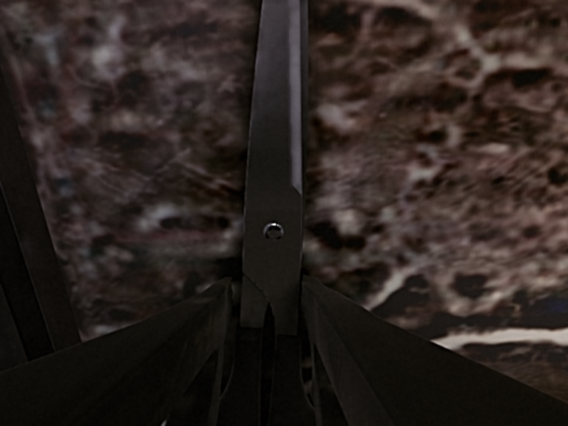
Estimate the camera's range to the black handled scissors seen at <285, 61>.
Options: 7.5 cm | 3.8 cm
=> 7.5 cm
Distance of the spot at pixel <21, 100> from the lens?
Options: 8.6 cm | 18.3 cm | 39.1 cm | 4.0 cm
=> 8.6 cm
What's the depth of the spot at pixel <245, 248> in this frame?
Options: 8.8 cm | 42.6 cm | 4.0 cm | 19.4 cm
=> 8.8 cm
